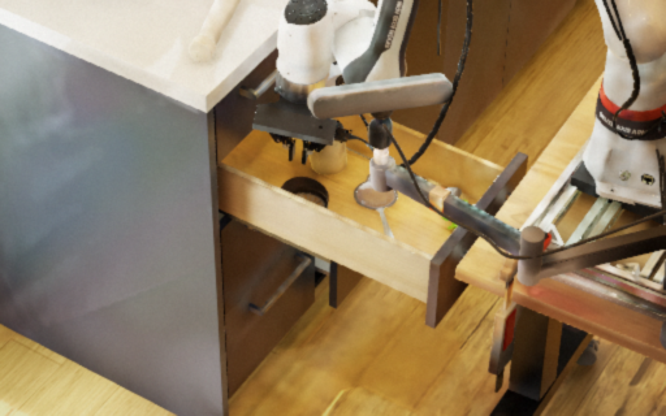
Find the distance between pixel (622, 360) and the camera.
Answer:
3.44 m
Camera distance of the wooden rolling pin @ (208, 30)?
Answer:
2.69 m
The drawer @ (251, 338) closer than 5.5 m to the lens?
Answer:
yes
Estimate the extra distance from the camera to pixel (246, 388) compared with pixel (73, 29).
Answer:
0.63 m
